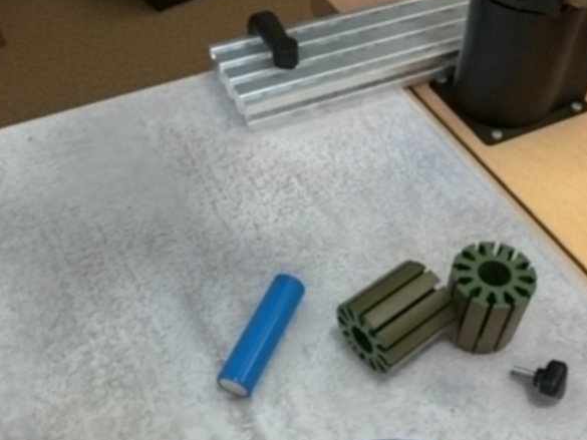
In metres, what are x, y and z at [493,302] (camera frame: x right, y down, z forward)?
(0.093, 0.039, 0.258)

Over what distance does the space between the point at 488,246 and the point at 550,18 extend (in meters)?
0.159

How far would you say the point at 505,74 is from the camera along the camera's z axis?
0.377 metres

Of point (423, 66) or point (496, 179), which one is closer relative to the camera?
point (496, 179)

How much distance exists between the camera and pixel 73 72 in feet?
5.903

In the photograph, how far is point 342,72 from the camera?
42.7 cm

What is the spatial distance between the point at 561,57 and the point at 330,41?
167 mm

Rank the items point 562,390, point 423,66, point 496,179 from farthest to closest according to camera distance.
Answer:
point 423,66, point 496,179, point 562,390

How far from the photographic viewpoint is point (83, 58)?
184.6 cm

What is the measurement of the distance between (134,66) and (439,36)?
1502 mm

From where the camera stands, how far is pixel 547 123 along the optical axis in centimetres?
40.6

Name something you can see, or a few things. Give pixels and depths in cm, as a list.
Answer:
- slotted cylinder (502, 306): 25.0 cm

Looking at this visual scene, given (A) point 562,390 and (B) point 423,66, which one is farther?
(B) point 423,66

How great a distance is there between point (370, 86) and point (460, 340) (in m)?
0.219

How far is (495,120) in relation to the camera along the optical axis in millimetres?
402

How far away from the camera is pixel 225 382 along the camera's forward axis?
0.267m

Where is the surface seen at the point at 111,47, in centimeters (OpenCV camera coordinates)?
(-52.9, -49.9, 188.0)

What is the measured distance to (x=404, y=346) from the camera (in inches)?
10.09
